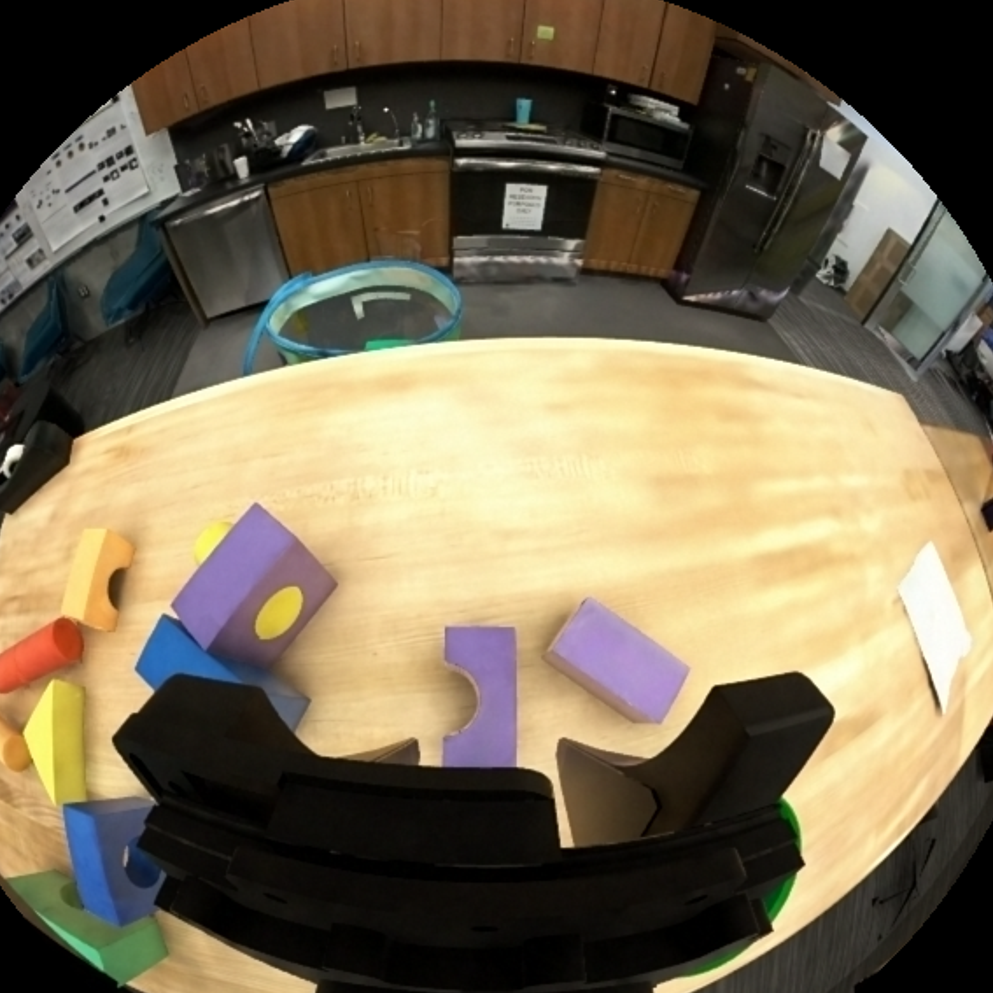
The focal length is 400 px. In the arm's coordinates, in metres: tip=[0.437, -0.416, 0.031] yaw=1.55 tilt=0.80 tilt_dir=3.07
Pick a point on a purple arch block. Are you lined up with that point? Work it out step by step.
Purple arch block: pixel (492, 655)
Spot straight below the gripper: (483, 740)
Gap right in the picture ≈ 0.004 m
Gap up in the picture ≈ 0.044 m
Picture right, in the arm's axes = (cos(yaw), sin(yaw)) = (cos(1.55), sin(1.55)) = (0.021, 1.000)
Picture up, in the arm's axes = (-sin(yaw), cos(yaw)) = (-1.000, 0.021)
Move = gap right × picture right + gap up × picture up = 0.004 × (0.021, 1.000) + 0.044 × (-1.000, 0.021) = (-0.044, 0.005) m
Target = tip + move = (0.437, -0.416) + (-0.044, 0.005) = (0.393, -0.411) m
Length of the move = √((-0.044)² + 0.005²) = 0.044 m
Lined up (within 0.02 m)? 0.044 ≥ 0.02, so no
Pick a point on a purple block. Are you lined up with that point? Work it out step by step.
Purple block: pixel (247, 549)
Spot straight below the gripper: (483, 740)
Gap right in the picture ≈ -0.121 m
Gap up in the picture ≈ 0.086 m
Picture right, in the arm's axes = (cos(yaw), sin(yaw)) = (cos(1.55), sin(1.55)) = (0.021, 1.000)
Picture up, in the arm's axes = (-sin(yaw), cos(yaw)) = (-1.000, 0.021)
Move = gap right × picture right + gap up × picture up = -0.121 × (0.021, 1.000) + 0.086 × (-1.000, 0.021) = (-0.089, -0.119) m
Target = tip + move = (0.437, -0.416) + (-0.089, -0.119) = (0.348, -0.535) m
Length of the move = √((-0.089)² + (-0.119)²) = 0.149 m
Lined up (within 0.02 m)? 0.149 ≥ 0.02, so no
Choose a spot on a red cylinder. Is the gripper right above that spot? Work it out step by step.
Red cylinder: pixel (49, 657)
Spot straight below the gripper: (483, 740)
Gap right in the picture ≈ -0.353 m
Gap up in the picture ≈ 0.005 m
Picture right, in the arm's axes = (cos(yaw), sin(yaw)) = (cos(1.55), sin(1.55)) = (0.021, 1.000)
Picture up, in the arm's axes = (-sin(yaw), cos(yaw)) = (-1.000, 0.021)
Move = gap right × picture right + gap up × picture up = -0.353 × (0.021, 1.000) + 0.005 × (-1.000, 0.021) = (-0.012, -0.353) m
Target = tip + move = (0.437, -0.416) + (-0.012, -0.353) = (0.425, -0.769) m
Length of the move = √((-0.012)² + (-0.353)²) = 0.353 m
Lined up (within 0.02 m)? 0.353 ≥ 0.02, so no
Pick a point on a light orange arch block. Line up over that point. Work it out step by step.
Light orange arch block: pixel (86, 564)
Spot straight below the gripper: (483, 740)
Gap right in the picture ≈ -0.310 m
Gap up in the picture ≈ 0.085 m
Picture right, in the arm's axes = (cos(yaw), sin(yaw)) = (cos(1.55), sin(1.55)) = (0.021, 1.000)
Picture up, in the arm's axes = (-sin(yaw), cos(yaw)) = (-1.000, 0.021)
Move = gap right × picture right + gap up × picture up = -0.310 × (0.021, 1.000) + 0.085 × (-1.000, 0.021) = (-0.092, -0.308) m
Target = tip + move = (0.437, -0.416) + (-0.092, -0.308) = (0.345, -0.724) m
Length of the move = √((-0.092)² + (-0.308)²) = 0.321 m
Lined up to begin with (within 0.02 m)? 0.321 ≥ 0.02, so no
